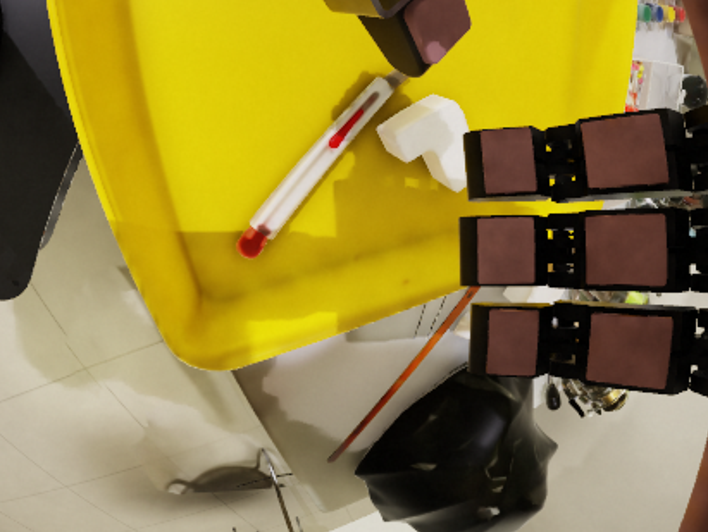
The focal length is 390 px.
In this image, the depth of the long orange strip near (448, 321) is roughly 37.6 centimeters.
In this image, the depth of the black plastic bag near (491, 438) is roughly 36.7 centimeters.
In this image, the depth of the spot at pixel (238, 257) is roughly 24.8 centimeters.
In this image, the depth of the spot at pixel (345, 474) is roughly 48.0 centimeters.
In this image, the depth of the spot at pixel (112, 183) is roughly 15.5 centimeters.
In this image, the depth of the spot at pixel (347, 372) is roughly 35.9 centimeters.
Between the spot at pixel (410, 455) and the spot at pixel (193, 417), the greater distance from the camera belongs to the spot at pixel (193, 417).
